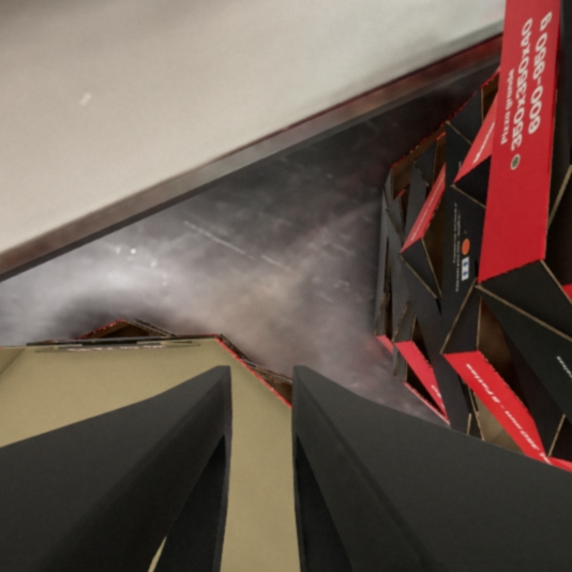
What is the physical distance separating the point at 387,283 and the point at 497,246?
252 mm

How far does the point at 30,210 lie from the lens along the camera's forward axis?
0.307 metres

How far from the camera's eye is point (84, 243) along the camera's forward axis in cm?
46.4

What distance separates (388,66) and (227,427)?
30.0 centimetres

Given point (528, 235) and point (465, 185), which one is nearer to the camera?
point (528, 235)

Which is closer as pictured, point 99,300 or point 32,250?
point 32,250

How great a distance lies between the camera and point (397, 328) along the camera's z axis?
37.2 cm

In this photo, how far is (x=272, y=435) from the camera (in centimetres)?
39.0

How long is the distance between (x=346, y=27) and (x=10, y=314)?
1.212 ft

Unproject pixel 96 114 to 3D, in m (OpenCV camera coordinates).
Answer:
(-0.117, -0.106, 0.317)

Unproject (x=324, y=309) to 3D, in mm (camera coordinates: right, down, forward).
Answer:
(36, 22, 485)

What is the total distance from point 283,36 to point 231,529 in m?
0.349

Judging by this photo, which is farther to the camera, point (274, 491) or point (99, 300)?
point (99, 300)

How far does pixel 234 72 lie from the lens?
32.6cm

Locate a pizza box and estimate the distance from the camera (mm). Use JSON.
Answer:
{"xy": [525, 125], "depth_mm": 201}

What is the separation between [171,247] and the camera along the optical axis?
47.6cm

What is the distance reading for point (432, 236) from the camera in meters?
0.355

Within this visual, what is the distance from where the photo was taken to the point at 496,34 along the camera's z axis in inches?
13.31
